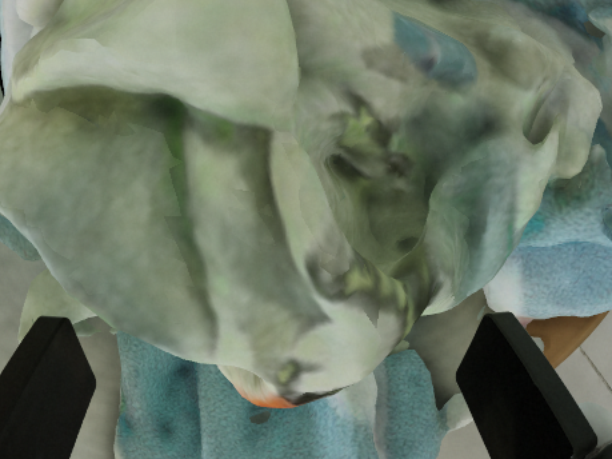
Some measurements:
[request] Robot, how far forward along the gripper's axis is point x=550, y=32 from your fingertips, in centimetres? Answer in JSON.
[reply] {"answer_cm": 4.3}
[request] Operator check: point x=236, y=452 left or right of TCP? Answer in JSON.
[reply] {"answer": "left"}
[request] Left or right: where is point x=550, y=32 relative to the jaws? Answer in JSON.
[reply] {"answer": "right"}
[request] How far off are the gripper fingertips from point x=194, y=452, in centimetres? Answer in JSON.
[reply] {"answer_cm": 13.5}
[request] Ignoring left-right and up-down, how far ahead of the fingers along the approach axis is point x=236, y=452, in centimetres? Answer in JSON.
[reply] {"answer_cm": 2.3}
